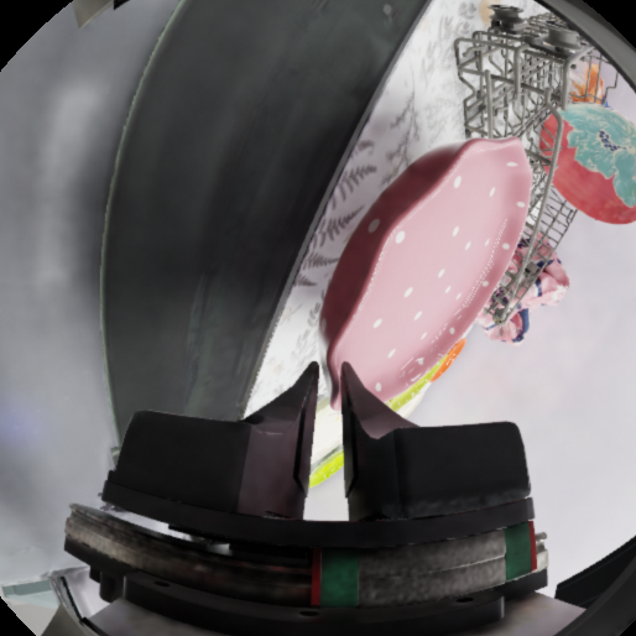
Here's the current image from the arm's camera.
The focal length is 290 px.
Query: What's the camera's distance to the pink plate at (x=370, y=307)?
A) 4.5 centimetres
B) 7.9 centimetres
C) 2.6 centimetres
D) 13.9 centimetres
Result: D) 13.9 centimetres
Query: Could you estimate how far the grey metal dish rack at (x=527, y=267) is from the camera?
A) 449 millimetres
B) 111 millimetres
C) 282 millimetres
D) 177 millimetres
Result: A) 449 millimetres
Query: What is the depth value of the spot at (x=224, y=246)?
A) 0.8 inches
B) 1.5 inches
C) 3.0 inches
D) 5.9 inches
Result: D) 5.9 inches
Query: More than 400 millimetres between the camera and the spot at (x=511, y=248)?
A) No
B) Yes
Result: A) No
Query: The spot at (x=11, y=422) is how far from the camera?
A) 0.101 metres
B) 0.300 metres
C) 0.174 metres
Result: A) 0.101 metres
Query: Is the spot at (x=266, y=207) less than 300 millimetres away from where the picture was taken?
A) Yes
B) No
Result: A) Yes
